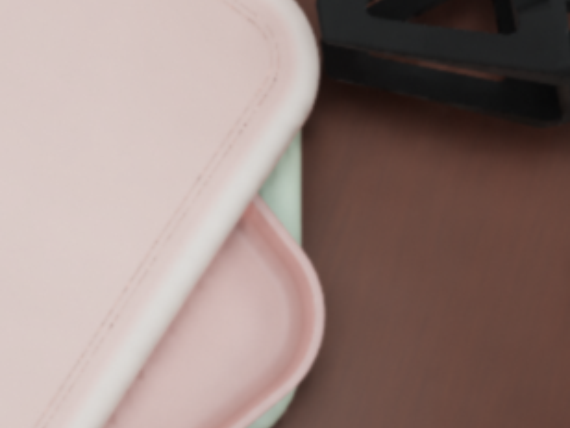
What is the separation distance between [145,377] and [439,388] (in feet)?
0.373

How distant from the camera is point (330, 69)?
962 millimetres

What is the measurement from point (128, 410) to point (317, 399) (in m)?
0.079

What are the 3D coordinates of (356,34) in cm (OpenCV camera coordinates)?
(2.2, -5.5, 89.3)

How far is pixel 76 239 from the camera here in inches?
35.67

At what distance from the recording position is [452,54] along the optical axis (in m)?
0.885

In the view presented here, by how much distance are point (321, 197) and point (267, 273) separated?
54mm

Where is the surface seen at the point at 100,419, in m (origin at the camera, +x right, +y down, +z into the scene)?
(-0.058, 0.064, 0.901)

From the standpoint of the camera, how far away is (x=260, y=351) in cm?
94.4

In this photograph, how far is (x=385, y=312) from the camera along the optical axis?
99.1cm

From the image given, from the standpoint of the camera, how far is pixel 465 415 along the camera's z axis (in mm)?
991

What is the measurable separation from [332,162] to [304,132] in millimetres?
14

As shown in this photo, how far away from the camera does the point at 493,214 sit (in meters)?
1.006

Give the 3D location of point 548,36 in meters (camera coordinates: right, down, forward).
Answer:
(0.079, -0.053, 0.873)

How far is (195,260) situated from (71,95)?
0.065 m

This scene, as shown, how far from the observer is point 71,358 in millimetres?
899

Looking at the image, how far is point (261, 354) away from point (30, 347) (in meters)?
0.086

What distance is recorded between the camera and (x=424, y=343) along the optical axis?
0.992m
